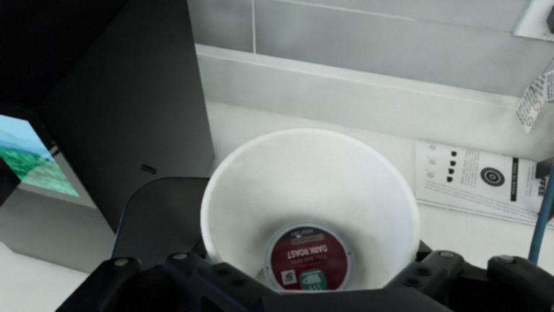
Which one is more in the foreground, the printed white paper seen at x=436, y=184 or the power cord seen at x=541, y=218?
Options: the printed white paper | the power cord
the power cord
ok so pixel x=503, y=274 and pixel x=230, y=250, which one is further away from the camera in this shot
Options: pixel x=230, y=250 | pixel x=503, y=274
pixel x=230, y=250
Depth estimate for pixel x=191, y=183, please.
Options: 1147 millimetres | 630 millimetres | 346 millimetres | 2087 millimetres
346 millimetres
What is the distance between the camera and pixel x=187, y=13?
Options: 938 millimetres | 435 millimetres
435 millimetres
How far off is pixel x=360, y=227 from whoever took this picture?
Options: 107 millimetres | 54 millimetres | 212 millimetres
212 millimetres
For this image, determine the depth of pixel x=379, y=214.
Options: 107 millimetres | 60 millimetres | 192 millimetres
192 millimetres
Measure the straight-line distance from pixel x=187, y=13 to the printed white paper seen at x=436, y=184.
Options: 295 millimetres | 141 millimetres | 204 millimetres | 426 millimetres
426 millimetres
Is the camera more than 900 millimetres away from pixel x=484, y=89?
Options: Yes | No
No
